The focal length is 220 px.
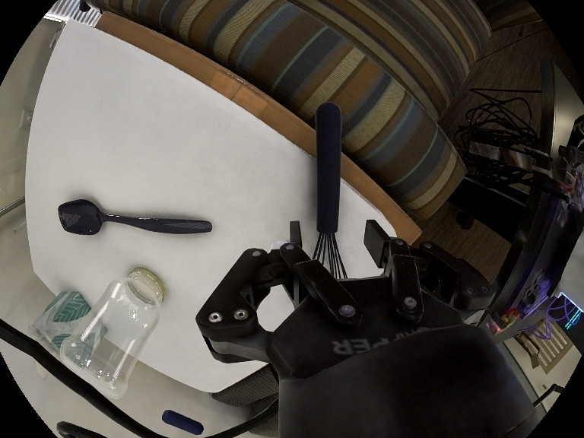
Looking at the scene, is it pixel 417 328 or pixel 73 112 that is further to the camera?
pixel 73 112

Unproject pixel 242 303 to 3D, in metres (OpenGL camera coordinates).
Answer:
(-0.020, -0.033, -0.082)

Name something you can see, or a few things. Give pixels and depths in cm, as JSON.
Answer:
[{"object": "dark spoon", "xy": [77, 211], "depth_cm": 21.0}, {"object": "dark whisk", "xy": [324, 124], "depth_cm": 17.7}, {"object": "clear jar", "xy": [120, 318], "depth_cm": 17.1}, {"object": "gold jar lid", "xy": [142, 269], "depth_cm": 25.2}]

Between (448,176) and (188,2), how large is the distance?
43.6cm

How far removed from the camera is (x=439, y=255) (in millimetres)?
107

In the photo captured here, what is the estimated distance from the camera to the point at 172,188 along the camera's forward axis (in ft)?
0.703

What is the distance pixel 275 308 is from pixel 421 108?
1.101 feet

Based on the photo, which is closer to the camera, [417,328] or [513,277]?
[417,328]

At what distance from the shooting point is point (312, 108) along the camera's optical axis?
24.2 cm

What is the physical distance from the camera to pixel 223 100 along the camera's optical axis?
182 mm

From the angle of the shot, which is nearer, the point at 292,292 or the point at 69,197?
the point at 292,292

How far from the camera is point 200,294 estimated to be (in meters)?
0.274

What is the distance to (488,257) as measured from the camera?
111.8 cm

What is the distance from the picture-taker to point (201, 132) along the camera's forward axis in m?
0.193

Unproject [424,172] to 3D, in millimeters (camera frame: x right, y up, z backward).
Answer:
(186, 64, -266)

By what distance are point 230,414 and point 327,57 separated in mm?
984

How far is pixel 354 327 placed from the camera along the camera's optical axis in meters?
0.068

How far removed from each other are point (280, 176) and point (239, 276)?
13.4 centimetres
